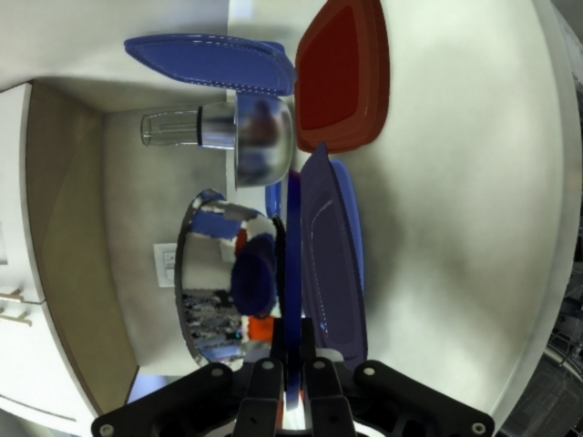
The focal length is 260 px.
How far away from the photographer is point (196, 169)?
0.634 m

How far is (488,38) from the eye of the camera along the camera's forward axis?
71 millimetres

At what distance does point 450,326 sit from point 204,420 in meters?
0.125

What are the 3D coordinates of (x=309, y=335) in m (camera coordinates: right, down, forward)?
(0.008, 0.056, 0.115)

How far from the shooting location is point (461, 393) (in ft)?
0.308

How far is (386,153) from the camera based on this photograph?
0.546 ft

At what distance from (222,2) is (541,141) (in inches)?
11.95

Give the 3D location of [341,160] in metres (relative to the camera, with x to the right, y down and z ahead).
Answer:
(0.047, -0.055, 0.240)

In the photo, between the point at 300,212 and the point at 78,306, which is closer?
the point at 300,212

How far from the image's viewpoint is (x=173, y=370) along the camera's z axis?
2.286ft

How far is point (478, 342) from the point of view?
91mm

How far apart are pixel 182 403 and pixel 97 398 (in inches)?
24.28

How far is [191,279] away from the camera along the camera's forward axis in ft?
0.853

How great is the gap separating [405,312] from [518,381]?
3.41 inches

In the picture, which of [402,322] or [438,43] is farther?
[402,322]

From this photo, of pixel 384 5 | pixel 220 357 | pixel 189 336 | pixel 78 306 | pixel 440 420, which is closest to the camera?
pixel 440 420

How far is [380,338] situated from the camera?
0.587ft
